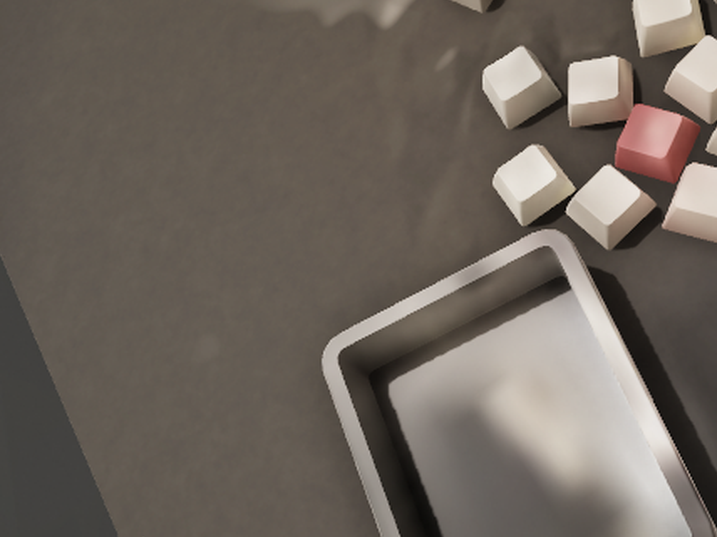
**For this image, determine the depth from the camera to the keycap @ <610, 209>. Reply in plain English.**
About 27.1cm from the camera.

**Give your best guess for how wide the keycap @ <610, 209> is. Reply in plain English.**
Roughly 1.9cm.

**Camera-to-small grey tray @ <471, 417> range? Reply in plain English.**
That's 27.5cm.

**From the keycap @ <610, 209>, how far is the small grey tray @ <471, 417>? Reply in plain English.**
About 6.7cm.

